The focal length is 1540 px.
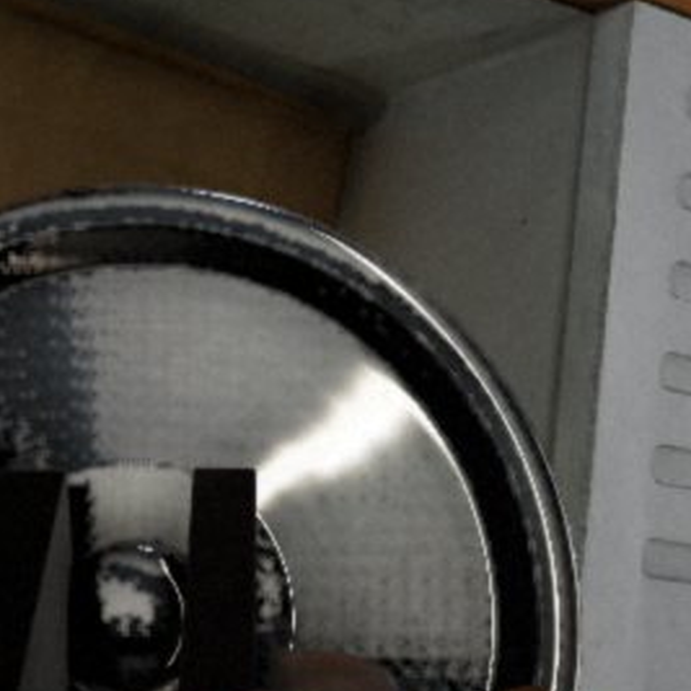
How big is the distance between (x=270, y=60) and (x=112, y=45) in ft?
0.136

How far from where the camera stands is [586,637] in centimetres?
29.1

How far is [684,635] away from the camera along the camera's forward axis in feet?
0.999

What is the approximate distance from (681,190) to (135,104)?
12.0 centimetres

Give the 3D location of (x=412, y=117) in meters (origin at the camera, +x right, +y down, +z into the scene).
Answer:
(0.016, -0.054, 0.371)

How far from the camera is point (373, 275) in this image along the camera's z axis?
0.575 ft

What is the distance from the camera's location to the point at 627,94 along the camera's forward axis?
306mm

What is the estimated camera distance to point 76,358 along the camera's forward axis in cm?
17.4

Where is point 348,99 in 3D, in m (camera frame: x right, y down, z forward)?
(0.001, -0.061, 0.386)

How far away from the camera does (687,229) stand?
0.312 metres

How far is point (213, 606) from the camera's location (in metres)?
0.136

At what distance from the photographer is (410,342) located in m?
0.175

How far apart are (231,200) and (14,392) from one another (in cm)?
3.3

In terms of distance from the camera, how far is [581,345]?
0.303m

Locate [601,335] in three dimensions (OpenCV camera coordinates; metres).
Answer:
(0.049, -0.002, 0.299)
